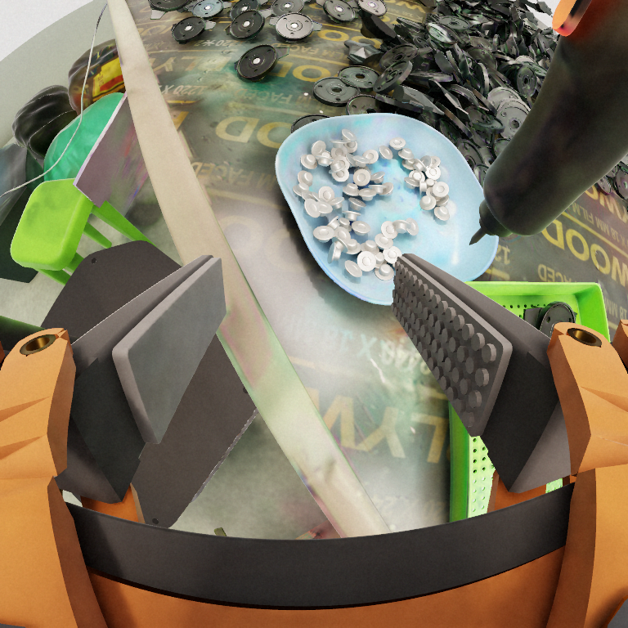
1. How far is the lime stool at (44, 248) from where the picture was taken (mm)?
It's roughly 499 mm from the lens.
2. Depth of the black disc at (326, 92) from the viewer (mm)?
The black disc at (326, 92) sits about 234 mm away.
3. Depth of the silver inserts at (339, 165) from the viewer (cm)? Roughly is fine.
It's about 20 cm away.
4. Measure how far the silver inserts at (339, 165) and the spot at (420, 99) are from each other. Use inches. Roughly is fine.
The distance is about 3 in.
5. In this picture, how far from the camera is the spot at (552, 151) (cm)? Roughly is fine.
Roughly 6 cm from the viewpoint.
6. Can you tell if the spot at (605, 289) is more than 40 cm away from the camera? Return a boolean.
False
